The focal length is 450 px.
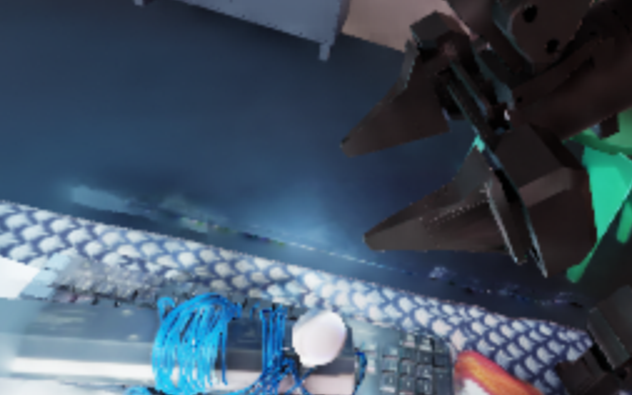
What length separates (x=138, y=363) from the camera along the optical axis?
1.285ft

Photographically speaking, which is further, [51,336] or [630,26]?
[51,336]

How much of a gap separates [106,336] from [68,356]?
0.104ft

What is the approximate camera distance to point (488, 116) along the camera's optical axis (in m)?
0.234

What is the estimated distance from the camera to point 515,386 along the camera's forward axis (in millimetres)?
494

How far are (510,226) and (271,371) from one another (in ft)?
0.869

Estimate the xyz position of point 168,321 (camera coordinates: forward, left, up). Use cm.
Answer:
(39.6, 12.0, -10.8)

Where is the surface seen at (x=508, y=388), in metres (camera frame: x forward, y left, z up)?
(0.487, -0.232, -0.229)

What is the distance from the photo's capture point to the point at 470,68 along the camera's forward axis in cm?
28.3

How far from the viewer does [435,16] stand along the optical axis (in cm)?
29.5

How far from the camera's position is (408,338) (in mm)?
510

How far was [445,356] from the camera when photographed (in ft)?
1.648

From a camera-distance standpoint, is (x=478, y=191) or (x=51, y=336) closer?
(x=478, y=191)

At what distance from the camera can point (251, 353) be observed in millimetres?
391

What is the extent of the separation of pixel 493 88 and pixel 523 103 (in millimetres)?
53

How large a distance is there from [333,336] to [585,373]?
0.316m
